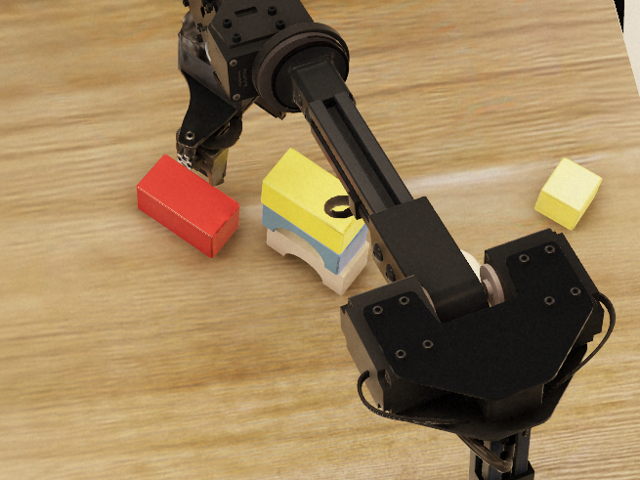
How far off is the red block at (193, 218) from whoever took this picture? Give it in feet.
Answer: It's about 4.0 ft away.
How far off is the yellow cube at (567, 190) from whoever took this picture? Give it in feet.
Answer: It's about 4.1 ft away.
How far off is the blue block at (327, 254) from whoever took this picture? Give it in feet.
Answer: It's about 3.9 ft away.
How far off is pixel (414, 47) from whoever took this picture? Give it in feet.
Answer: It's about 4.3 ft away.
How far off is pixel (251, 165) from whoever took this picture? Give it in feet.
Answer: It's about 4.2 ft away.
